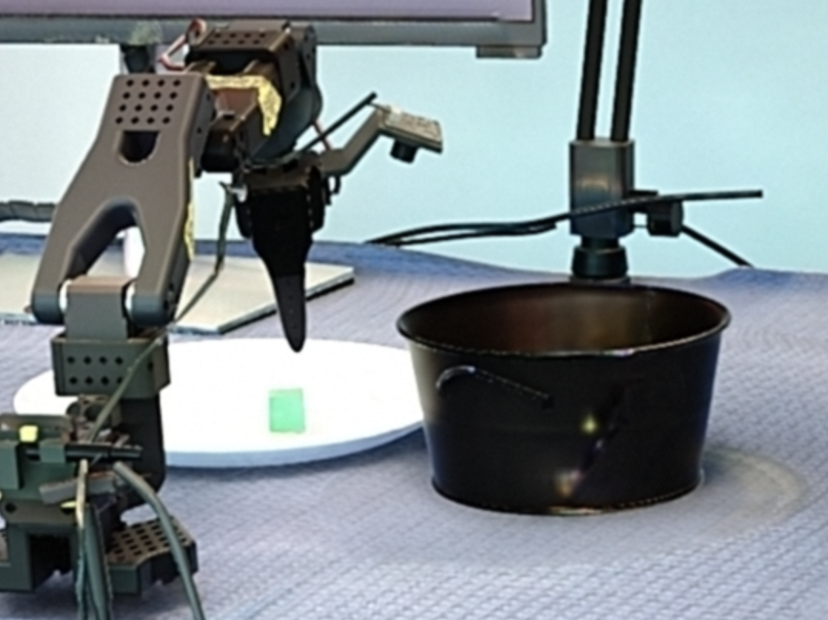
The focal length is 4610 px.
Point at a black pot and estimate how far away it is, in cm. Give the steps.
Pixel: (593, 371)
Endpoints: (417, 399), (712, 399)
Size in pixels = 712 - 417 = 295 px
True size: about 14.9 cm
Depth = focal length * true size / size in pixels = 4610 * 14.9 / 295 = 232.8 cm
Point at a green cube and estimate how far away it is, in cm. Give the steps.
Pixel: (285, 410)
Endpoints: (286, 387), (286, 432)
Size in pixels = 432 - 387 = 45 px
True size: about 2.5 cm
Depth = focal length * true size / size in pixels = 4610 * 2.5 / 45 = 256.1 cm
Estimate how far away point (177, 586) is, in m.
2.20
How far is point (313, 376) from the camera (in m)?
2.59
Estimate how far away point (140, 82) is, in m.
2.26
